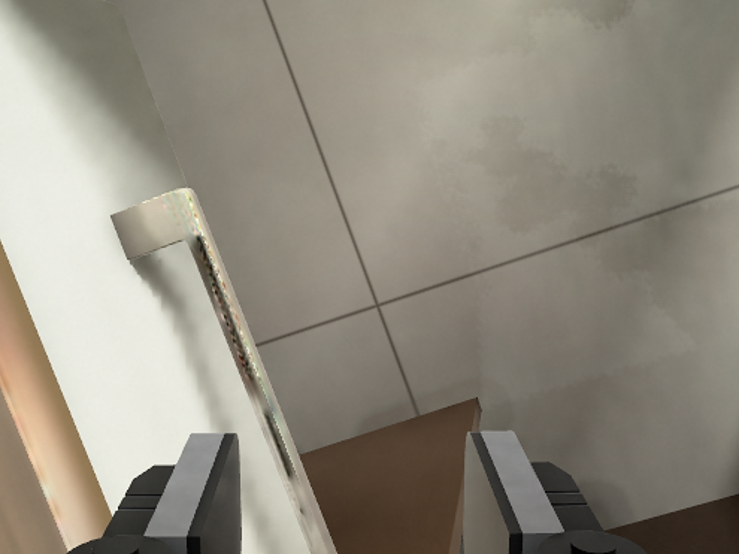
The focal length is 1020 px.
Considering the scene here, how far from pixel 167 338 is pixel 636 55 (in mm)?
827

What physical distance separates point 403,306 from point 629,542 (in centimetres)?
101.9

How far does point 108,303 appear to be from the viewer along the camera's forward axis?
1.053 feet

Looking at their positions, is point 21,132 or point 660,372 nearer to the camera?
point 21,132

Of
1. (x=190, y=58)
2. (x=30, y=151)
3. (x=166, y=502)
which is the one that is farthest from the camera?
(x=190, y=58)

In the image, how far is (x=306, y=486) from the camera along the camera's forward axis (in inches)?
13.85

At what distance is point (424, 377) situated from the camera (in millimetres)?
1141

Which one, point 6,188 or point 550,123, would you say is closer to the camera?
point 6,188

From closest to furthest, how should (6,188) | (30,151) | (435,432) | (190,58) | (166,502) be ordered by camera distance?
1. (166,502)
2. (6,188)
3. (30,151)
4. (435,432)
5. (190,58)

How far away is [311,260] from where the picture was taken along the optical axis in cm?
113.8

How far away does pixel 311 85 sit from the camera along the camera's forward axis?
1110 mm

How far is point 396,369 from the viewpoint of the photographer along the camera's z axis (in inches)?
45.04

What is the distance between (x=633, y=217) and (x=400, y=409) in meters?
0.33

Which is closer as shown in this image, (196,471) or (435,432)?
(196,471)

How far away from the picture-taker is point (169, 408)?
33.8 centimetres

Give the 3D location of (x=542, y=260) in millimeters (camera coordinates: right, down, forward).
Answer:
(188, -18, 1106)

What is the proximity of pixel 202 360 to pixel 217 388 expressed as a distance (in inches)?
0.51

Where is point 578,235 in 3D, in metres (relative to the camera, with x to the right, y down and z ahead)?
(0.225, -0.045, 1.097)

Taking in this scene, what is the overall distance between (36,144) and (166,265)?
80 mm

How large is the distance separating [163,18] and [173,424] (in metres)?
0.86

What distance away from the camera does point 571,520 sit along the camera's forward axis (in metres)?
0.13

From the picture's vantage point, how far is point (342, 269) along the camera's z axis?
1135 millimetres

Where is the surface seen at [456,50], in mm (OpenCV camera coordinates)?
(92, -241, 1085)
